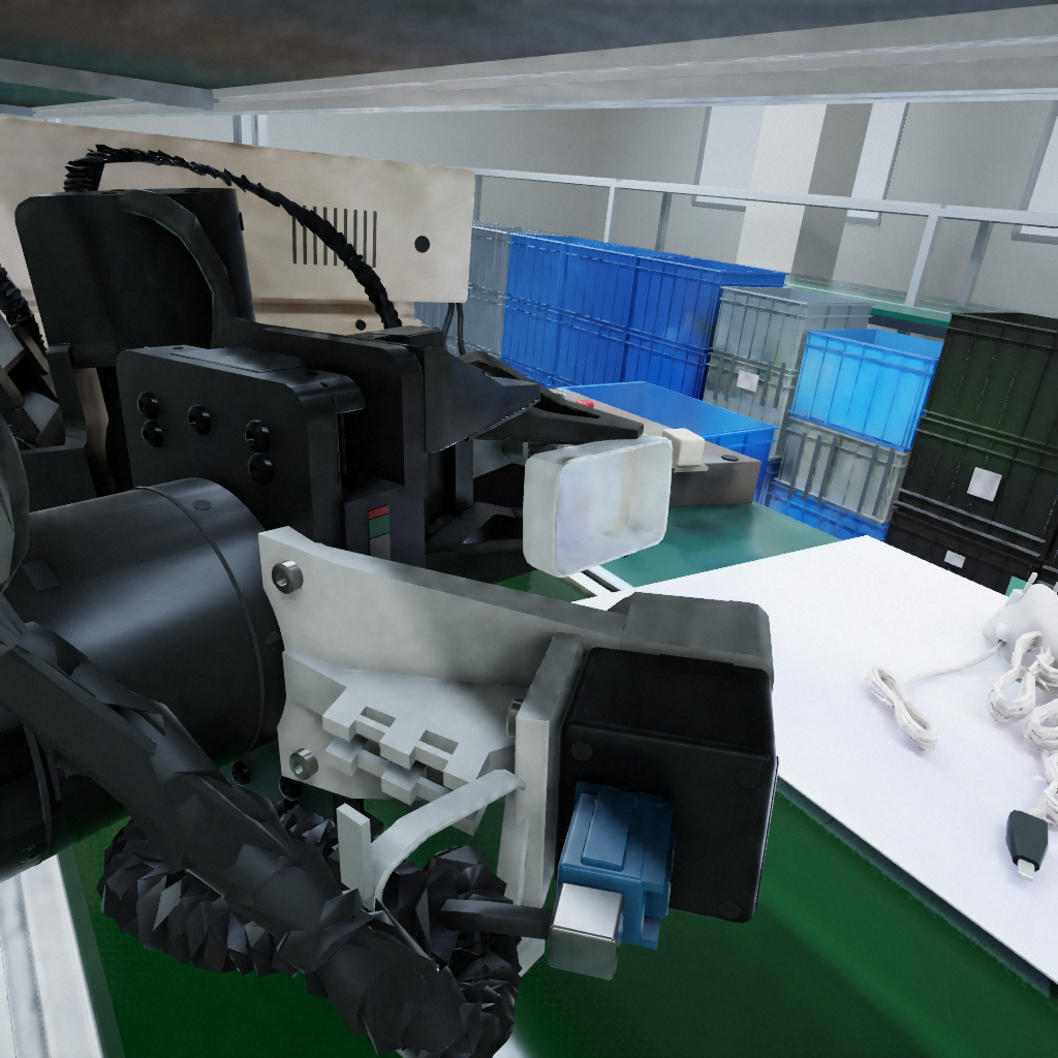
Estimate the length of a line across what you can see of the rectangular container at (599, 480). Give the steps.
Real size ≈ 4.1 cm
Edge pixels: (589, 443), (607, 561)
Size in pixels = √((607 − 589)² + (561 − 443)²) = 119 px
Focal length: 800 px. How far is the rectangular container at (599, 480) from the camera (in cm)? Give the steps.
Distance = focal length × real size ÷ size in pixels = 800 × 4.1 ÷ 119 = 27.6 cm
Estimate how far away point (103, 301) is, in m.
0.282
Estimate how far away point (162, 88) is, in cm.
110.4
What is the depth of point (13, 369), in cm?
31.2
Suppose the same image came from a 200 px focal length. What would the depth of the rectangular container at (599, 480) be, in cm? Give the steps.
Distance = focal length × real size ÷ size in pixels = 200 × 4.1 ÷ 119 = 6.9 cm
